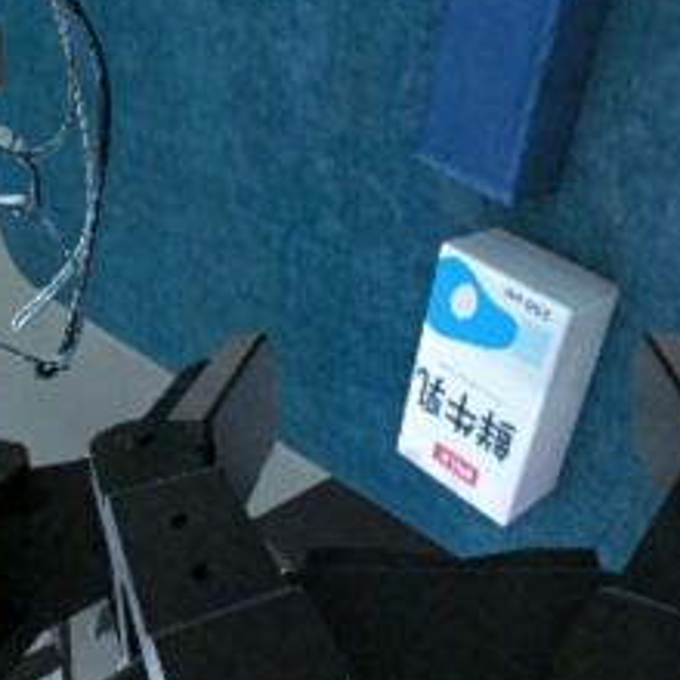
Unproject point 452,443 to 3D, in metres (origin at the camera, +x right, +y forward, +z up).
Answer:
(0.050, 0.356, -0.043)

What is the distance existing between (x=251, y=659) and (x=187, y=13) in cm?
47.4

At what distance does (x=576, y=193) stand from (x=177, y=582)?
10.95 inches

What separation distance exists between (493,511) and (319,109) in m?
0.217

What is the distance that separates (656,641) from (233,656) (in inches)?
1.25

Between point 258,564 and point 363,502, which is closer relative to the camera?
point 258,564

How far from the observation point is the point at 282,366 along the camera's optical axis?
0.501 m

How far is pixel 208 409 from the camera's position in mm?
125

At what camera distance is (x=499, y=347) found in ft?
1.057

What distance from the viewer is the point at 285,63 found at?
0.427m

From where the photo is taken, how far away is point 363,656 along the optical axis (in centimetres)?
7.6

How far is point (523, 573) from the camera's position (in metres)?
0.085

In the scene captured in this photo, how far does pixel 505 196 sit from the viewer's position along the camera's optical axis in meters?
0.302

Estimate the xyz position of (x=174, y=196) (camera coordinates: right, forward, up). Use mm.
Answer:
(-104, 538, 95)

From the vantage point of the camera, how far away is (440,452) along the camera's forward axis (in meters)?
0.363

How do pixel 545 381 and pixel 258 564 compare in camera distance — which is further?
pixel 545 381
